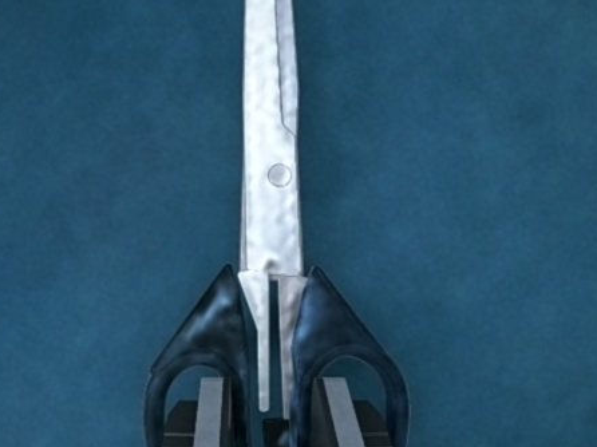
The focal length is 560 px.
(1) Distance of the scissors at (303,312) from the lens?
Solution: about 5.4 inches
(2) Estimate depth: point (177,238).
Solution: about 7.1 inches
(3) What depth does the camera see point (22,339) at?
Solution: about 6.7 inches
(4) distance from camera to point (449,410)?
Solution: about 7.2 inches
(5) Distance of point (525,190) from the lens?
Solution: about 7.6 inches
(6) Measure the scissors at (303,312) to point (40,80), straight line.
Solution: about 4.6 inches
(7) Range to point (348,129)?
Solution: about 7.5 inches
